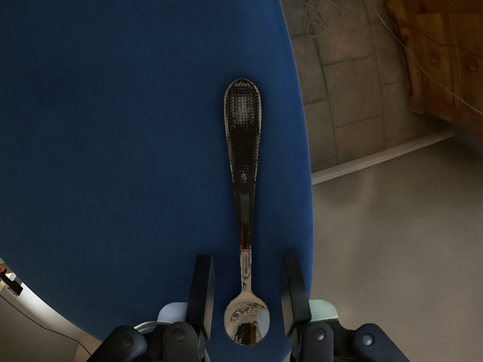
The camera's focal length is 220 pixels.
**In the image from the wrist camera, what shift lines the gripper up on the spot at pixel (179, 102)?
[A] 26 millimetres right; 78 millimetres up
[B] 26 millimetres left; 78 millimetres up
[C] 26 millimetres left; 78 millimetres down
[D] 26 millimetres right; 78 millimetres down**
[B] 26 millimetres left; 78 millimetres up

**Is 200 millimetres more than the distance from the fingertips to the spot at pixel (79, 48)?
[A] Yes
[B] No**
[A] Yes

**Is the spot at pixel (196, 181) to the gripper's left or to its right?
[A] right
[B] left**
[B] left

**how far till the fingertips are even with the spot at pixel (179, 102)**
7 millimetres.

**Forward gap along the approach axis between gripper tips and the spot at pixel (196, 181)?**
7 millimetres.

**Which way in the onboard image, up or down, gets the tool pointing at the spot at pixel (196, 181)?
[A] up
[B] down**
[A] up

